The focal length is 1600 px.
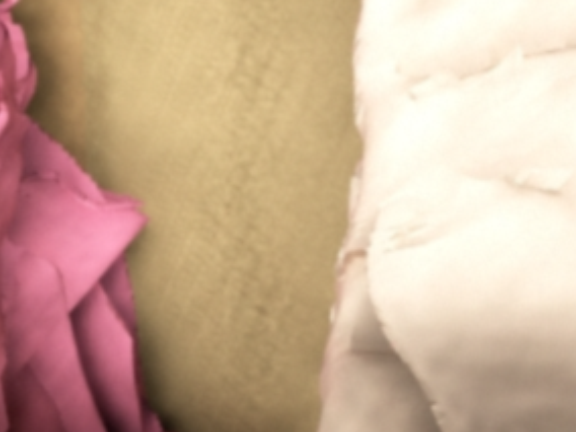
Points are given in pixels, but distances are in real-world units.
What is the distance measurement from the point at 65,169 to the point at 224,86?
0.109 feet

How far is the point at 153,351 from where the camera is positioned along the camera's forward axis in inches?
12.26

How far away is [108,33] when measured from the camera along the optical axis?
29.8 centimetres

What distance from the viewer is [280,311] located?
309mm

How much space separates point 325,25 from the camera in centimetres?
29.7

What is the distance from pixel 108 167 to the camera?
304 mm

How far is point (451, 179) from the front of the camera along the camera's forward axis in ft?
0.560

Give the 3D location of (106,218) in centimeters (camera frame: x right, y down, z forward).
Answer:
(-3.4, 0.0, 30.1)

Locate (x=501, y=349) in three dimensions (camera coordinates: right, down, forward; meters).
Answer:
(0.021, 0.013, 0.160)

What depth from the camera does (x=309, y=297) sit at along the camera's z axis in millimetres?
308

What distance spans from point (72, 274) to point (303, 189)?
0.152ft

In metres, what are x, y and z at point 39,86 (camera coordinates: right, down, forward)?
(-0.047, -0.024, 0.301)

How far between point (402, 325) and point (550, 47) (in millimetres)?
42

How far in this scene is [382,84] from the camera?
7.62 inches

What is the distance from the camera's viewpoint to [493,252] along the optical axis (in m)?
0.164
